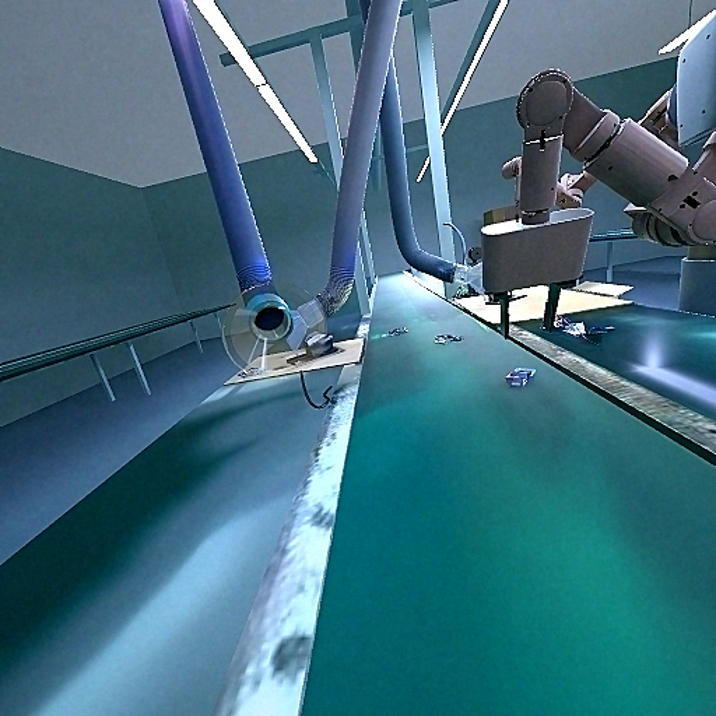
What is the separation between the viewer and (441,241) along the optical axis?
156.0cm

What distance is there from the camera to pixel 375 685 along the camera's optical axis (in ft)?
0.71

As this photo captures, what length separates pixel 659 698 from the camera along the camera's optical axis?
0.19m

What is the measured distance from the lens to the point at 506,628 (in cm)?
23.4

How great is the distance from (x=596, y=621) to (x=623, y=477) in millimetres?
172

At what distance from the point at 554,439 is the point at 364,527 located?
269 millimetres

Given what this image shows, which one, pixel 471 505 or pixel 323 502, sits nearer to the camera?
pixel 471 505

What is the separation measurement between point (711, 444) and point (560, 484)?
17.2 centimetres

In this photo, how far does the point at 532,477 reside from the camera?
1.214 feet

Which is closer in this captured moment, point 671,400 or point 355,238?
point 671,400

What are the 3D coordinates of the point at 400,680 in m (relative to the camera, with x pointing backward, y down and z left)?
(-0.217, 0.211, -0.028)

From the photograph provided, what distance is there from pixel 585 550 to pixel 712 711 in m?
0.10

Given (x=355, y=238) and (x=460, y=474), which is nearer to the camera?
(x=460, y=474)

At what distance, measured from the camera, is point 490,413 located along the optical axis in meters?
0.52

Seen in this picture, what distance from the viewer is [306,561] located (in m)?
0.31

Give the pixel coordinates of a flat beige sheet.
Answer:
(571, 304)

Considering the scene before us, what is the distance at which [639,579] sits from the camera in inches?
9.75

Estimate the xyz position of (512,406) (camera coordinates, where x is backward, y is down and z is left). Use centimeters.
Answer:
(-52.9, 7.7, -24.7)
